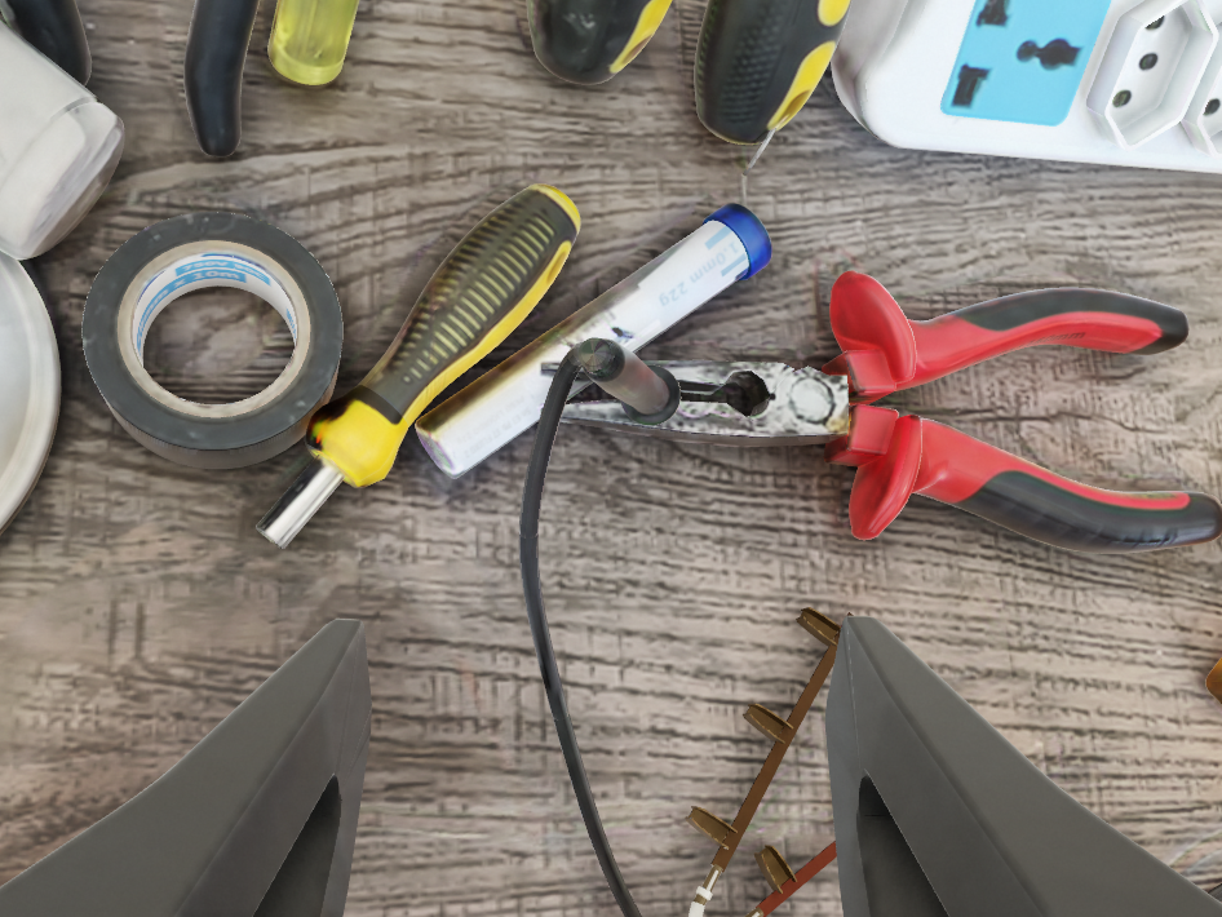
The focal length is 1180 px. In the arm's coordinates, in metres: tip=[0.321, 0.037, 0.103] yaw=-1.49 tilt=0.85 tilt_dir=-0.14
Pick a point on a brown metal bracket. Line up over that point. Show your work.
Brown metal bracket: at (713, 828)
Going straight down, the gripper lands at: (432, 689)
Error right in the picture ≈ 0.060 m
Error up in the picture ≈ -0.026 m
Picture right, in the arm's axes = (cos(yaw), sin(yaw)) = (cos(-1.49), sin(-1.49)) = (0.081, -0.997)
Picture up, in the arm's axes = (-sin(yaw), cos(yaw)) = (0.997, 0.081)
Move = error right × picture right + error up × picture up = 0.060 × (0.081, -0.997) + (-0.026) × (0.997, 0.081) = (-0.021, -0.062) m
Target = tip + move = (0.321, 0.037) + (-0.021, -0.062) = (0.300, -0.025) m
Distance to move = √((-0.021)² + (-0.062)²) = 0.065 m
Lined up already (within 0.02 m)? 0.065 ≥ 0.02, so no
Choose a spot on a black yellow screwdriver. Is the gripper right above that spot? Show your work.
Black yellow screwdriver: at (755, 57)
Going straight down, the gripper lands at: (432, 689)
Error right in the picture ≈ 0.057 m
Error up in the picture ≈ 0.137 m
Picture right, in the arm's axes = (cos(yaw), sin(yaw)) = (cos(-1.49), sin(-1.49)) = (0.081, -0.997)
Picture up, in the arm's axes = (-sin(yaw), cos(yaw)) = (0.997, 0.081)
Move = error right × picture right + error up × picture up = 0.057 × (0.081, -0.997) + 0.137 × (0.997, 0.081) = (0.141, -0.046) m
Target = tip + move = (0.321, 0.037) + (0.141, -0.046) = (0.462, -0.009) m
Distance to move = √(0.141² + (-0.046)²) = 0.148 m
Lined up (within 0.02 m)? 0.148 ≥ 0.02, so no
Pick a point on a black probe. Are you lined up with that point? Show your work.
Black probe: at (636, 380)
Going straight down, the gripper lands at: (432, 689)
Error right in the picture ≈ 0.018 m
Error up in the picture ≈ 0.046 m
Picture right, in the arm's axes = (cos(yaw), sin(yaw)) = (cos(-1.49), sin(-1.49)) = (0.081, -0.997)
Picture up, in the arm's axes = (-sin(yaw), cos(yaw)) = (0.997, 0.081)
Move = error right × picture right + error up × picture up = 0.018 × (0.081, -0.997) + 0.046 × (0.997, 0.081) = (0.047, -0.014) m
Target = tip + move = (0.321, 0.037) + (0.047, -0.014) = (0.368, 0.023) m
Distance to move = √(0.047² + (-0.014)²) = 0.049 m
Lined up (within 0.02 m)? 0.049 ≥ 0.02, so no
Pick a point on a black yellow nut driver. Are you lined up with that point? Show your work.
Black yellow nut driver: at (535, 244)
Going straight down, the gripper lands at: (432, 689)
Error right in the picture ≈ 0.013 m
Error up in the picture ≈ 0.092 m
Picture right, in the arm's axes = (cos(yaw), sin(yaw)) = (cos(-1.49), sin(-1.49)) = (0.081, -0.997)
Picture up, in the arm's axes = (-sin(yaw), cos(yaw)) = (0.997, 0.081)
Move = error right × picture right + error up × picture up = 0.013 × (0.081, -0.997) + 0.092 × (0.997, 0.081) = (0.093, -0.006) m
Target = tip + move = (0.321, 0.037) + (0.093, -0.006) = (0.414, 0.031) m
Distance to move = √(0.093² + (-0.006)²) = 0.093 m
Lined up (within 0.02 m)? 0.093 ≥ 0.02, so no
